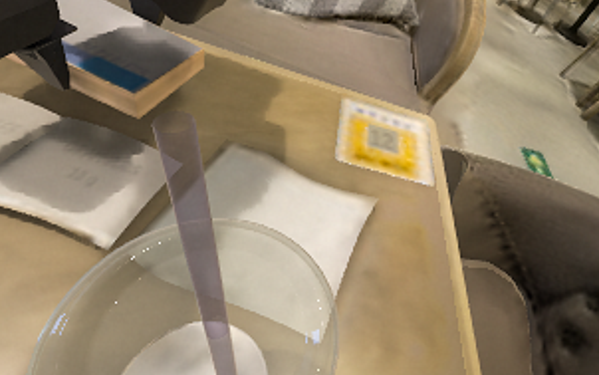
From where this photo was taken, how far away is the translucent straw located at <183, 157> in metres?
0.09 metres
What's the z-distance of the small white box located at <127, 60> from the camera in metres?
0.30 metres
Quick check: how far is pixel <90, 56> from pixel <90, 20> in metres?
0.04 metres
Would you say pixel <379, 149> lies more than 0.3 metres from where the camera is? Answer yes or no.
Yes
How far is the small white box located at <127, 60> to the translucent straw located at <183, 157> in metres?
0.24 metres
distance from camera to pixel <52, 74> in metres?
0.28 metres
